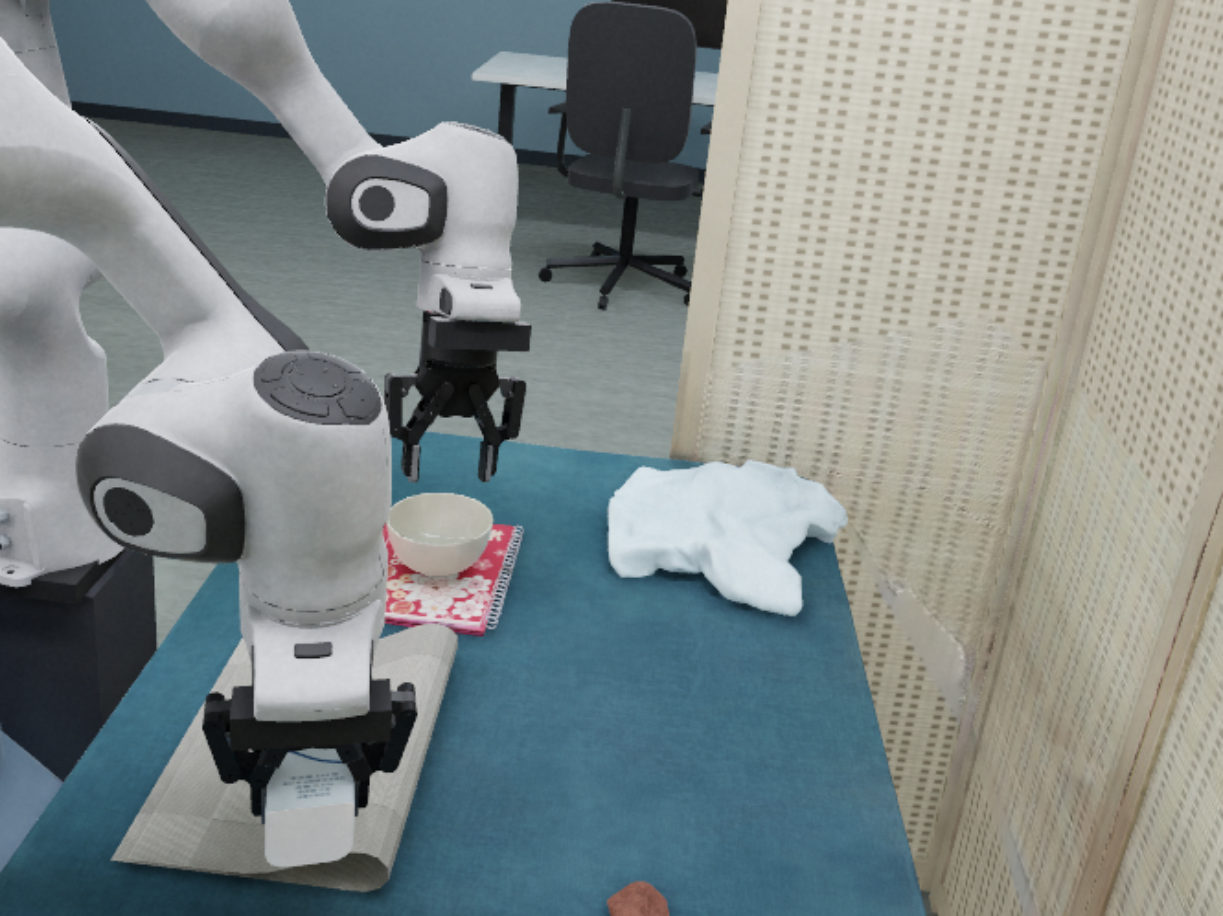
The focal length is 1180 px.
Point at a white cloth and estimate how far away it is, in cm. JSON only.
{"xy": [697, 530], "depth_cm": 142.4}
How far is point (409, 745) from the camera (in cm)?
100.5
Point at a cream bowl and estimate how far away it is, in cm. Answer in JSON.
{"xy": [431, 536], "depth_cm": 135.5}
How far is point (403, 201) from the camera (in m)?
1.071
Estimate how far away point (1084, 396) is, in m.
1.519
